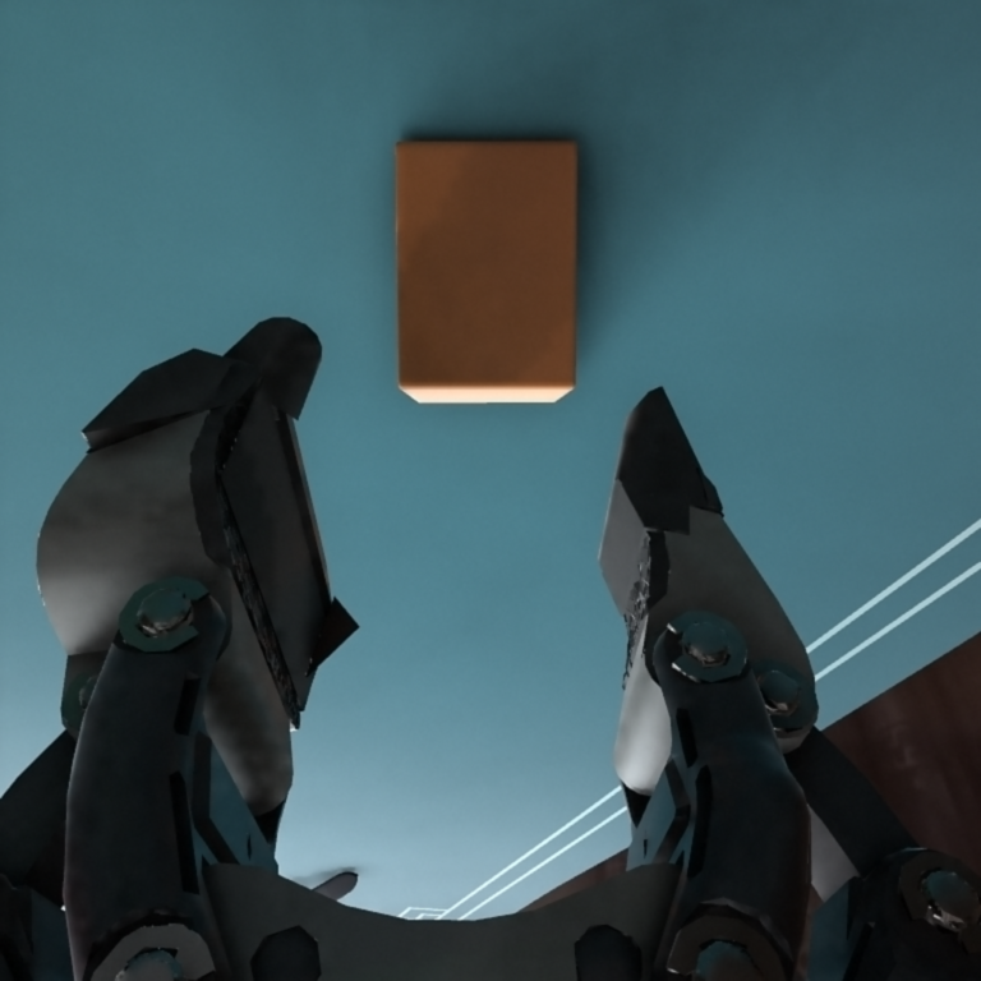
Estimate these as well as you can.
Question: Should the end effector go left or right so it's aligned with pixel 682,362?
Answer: Right

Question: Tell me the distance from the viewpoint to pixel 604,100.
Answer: 0.128m

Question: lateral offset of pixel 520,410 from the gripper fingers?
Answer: 0.010m to the right

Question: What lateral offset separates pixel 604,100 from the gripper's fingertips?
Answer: 0.022m to the right

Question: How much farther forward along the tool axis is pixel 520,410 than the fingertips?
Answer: 0.037m

